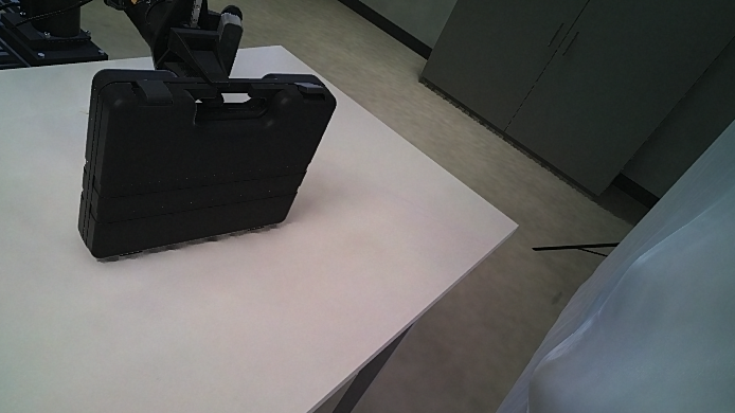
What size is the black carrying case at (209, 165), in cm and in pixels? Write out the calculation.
Physical size ≈ 26.7 cm
Endpoints: (85, 162), (306, 168)
Size in the image = √((306 - 85)² + (168 - 162)²) = 221 px
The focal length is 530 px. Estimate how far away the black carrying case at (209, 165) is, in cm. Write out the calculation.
Depth = focal length × physical size / size in the image = 530 × 26.7 / 221 = 64.0 cm
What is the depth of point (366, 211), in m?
0.88
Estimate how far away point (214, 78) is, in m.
0.54
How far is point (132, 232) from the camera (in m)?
0.59
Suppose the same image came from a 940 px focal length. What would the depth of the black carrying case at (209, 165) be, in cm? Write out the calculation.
Depth = focal length × physical size / size in the image = 940 × 26.7 / 221 = 113.6 cm
